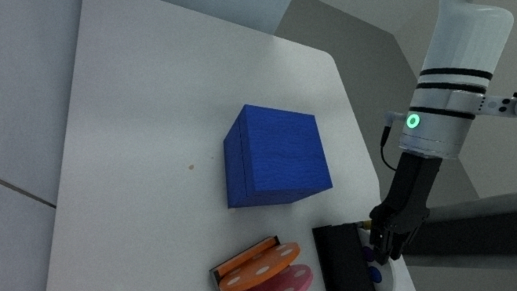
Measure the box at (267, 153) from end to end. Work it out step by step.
Physical span ≈ 15.5 cm
Edges: (224, 157), (323, 149)
Span in pixels = √((323 − 224)² + (157 − 149)²) = 99 px
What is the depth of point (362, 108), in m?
2.021
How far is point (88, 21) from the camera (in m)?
0.342
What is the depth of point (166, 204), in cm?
28.9
